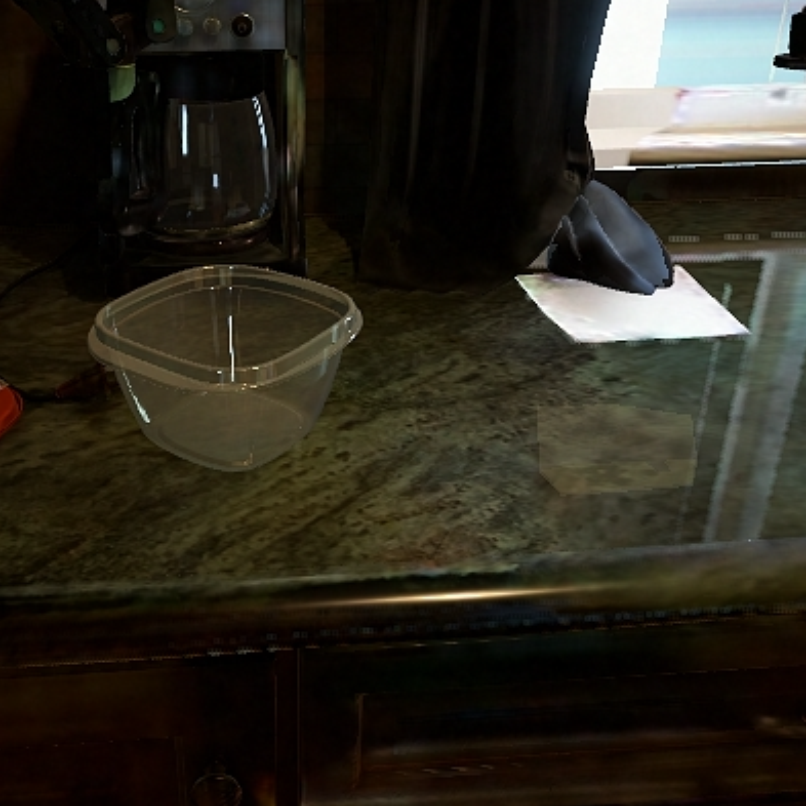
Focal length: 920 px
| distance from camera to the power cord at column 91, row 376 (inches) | 26 |
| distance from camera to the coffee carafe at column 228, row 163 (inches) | 32 |
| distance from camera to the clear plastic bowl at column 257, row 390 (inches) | 21 |
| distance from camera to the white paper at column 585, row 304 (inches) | 32 |
